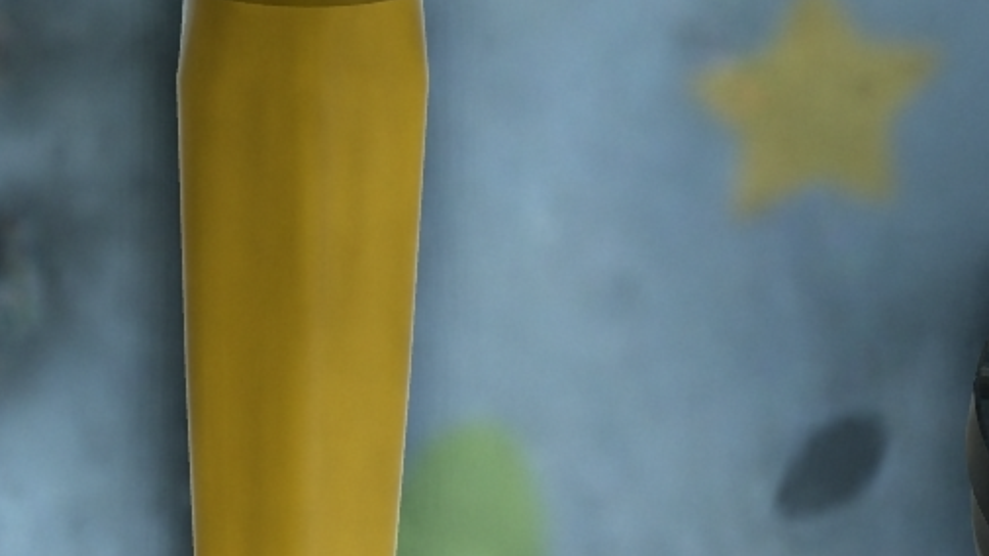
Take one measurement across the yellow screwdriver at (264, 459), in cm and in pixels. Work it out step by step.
Actual span ≈ 1.8 cm
Endpoints: (190, 459), (402, 459)
Span in the image = 402 - 190 = 212 px
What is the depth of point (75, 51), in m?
0.170
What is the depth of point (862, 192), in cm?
17.6
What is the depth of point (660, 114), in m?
0.173
